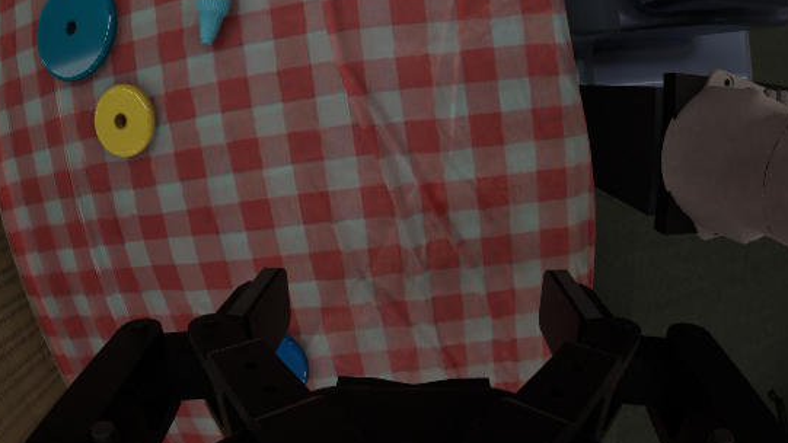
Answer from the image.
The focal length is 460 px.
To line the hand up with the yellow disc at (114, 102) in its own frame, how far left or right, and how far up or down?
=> Left: 308 millimetres / up: 68 millimetres
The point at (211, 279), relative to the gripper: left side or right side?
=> Left
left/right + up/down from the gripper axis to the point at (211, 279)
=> Left: 219 millimetres / down: 127 millimetres
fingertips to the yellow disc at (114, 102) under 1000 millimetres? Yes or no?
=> Yes
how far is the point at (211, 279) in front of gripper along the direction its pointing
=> Roughly 278 millimetres
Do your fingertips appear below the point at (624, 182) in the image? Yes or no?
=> Yes
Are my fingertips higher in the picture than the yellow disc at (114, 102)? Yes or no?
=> No
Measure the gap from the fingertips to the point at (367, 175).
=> Roughly 288 millimetres
